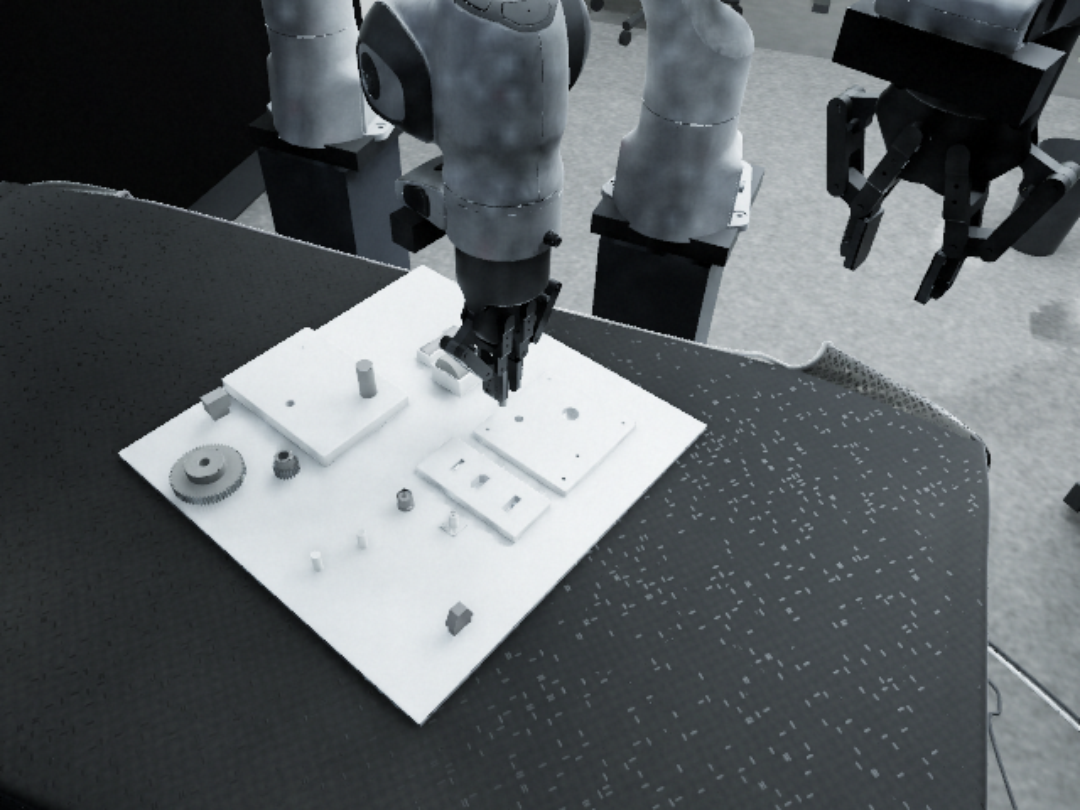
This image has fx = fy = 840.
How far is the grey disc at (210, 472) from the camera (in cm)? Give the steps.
Real span ~ 6.2 cm
Edge pixels: (174, 491), (242, 457)
Span in the image = sqrt((242 - 174)**2 + (491 - 457)**2) = 76 px
Distance = focal length * real span / span in the image = 840 * 6.2 / 76 = 68.5 cm
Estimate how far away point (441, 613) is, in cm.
65.2
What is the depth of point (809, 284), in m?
2.29
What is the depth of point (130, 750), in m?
0.57
